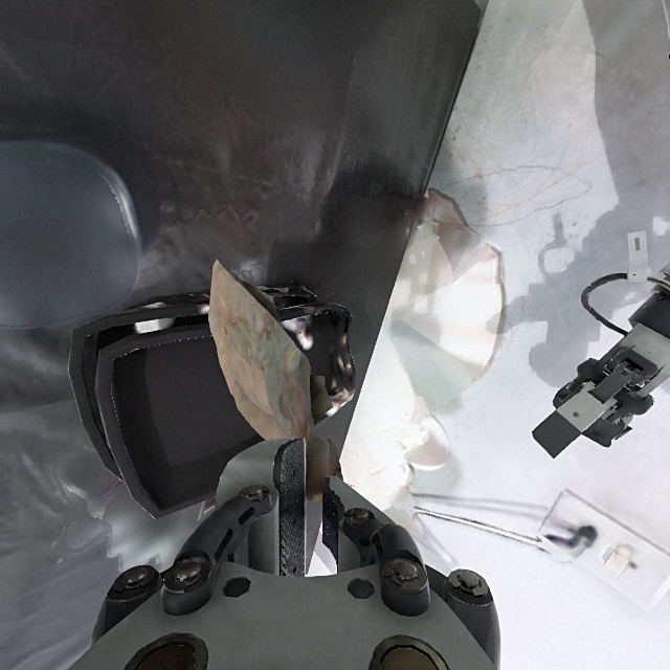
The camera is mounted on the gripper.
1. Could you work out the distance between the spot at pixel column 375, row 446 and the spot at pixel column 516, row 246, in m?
As the crow flies, the spot at pixel column 375, row 446 to the spot at pixel column 516, row 246 is 0.42 m.
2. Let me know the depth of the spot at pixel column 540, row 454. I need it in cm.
The spot at pixel column 540, row 454 sits 47 cm from the camera.
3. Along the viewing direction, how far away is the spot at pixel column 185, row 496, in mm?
The camera sees the spot at pixel column 185, row 496 at a depth of 323 mm.
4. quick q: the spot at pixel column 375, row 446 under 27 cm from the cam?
Nope.
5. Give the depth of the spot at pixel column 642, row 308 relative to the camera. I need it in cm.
Measured from the camera, the spot at pixel column 642, row 308 is 27 cm away.
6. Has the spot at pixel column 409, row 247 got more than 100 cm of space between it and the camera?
Nope.
